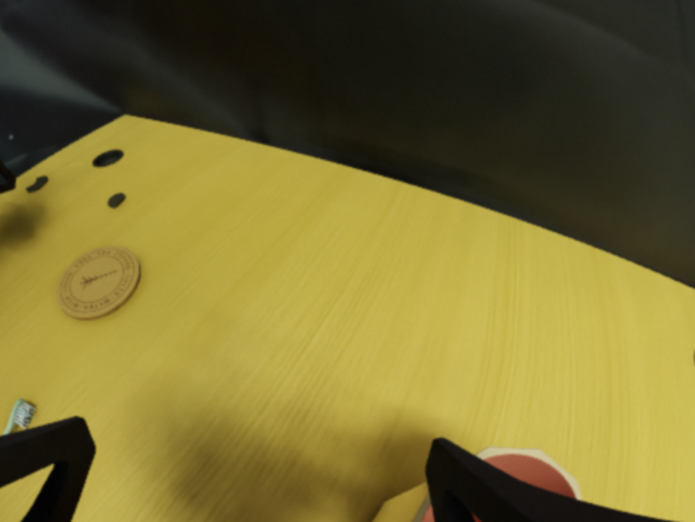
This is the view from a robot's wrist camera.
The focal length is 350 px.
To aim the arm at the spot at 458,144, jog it 180 mm to the right and 109 mm up.
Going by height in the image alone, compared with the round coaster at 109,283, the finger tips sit lower.
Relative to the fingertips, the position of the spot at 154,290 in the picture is higher.
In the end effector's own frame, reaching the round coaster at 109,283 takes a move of 175 mm to the left, 26 mm down and 216 mm forward.
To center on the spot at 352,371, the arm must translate right.
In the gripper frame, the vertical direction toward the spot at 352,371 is down.
